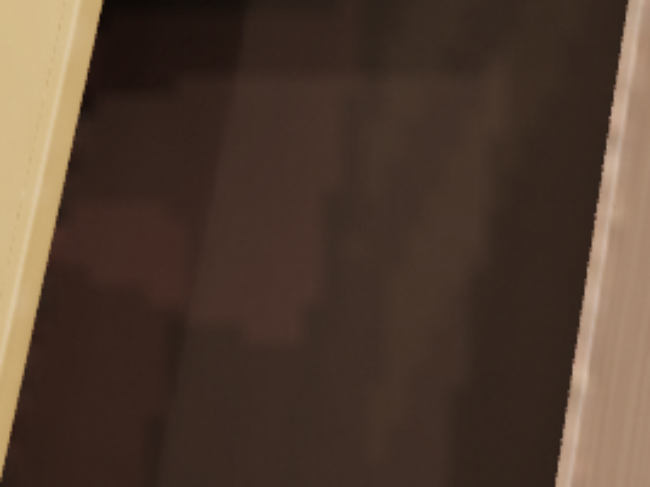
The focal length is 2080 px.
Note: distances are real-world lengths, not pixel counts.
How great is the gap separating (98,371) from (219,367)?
64 mm

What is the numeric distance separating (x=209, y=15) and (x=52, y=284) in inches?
5.18

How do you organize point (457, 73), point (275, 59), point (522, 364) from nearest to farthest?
1. point (522, 364)
2. point (457, 73)
3. point (275, 59)

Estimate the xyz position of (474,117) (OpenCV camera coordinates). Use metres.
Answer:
(0.056, -0.048, 0.790)

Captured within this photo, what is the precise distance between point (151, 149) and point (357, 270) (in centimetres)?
13.0

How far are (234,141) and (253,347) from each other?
91mm

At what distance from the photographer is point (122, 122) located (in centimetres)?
90.1

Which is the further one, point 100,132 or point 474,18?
point 100,132

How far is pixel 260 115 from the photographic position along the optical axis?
855 millimetres

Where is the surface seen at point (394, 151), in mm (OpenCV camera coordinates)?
(27, -36, 808)

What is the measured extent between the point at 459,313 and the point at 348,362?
0.051m

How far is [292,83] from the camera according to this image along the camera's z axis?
0.850m

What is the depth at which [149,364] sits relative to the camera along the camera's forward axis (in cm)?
85.0

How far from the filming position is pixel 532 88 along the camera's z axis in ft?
2.550

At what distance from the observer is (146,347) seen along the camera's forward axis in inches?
33.61

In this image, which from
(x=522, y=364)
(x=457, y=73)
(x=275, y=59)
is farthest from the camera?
(x=275, y=59)

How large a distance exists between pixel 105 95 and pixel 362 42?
13.5 cm

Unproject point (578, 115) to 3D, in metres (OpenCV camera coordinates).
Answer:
(0.093, -0.047, 0.761)

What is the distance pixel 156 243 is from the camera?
2.847 ft

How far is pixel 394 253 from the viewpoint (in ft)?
2.602

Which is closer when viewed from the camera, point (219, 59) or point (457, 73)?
point (457, 73)

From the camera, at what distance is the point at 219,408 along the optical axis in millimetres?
821

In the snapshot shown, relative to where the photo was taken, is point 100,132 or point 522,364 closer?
point 522,364
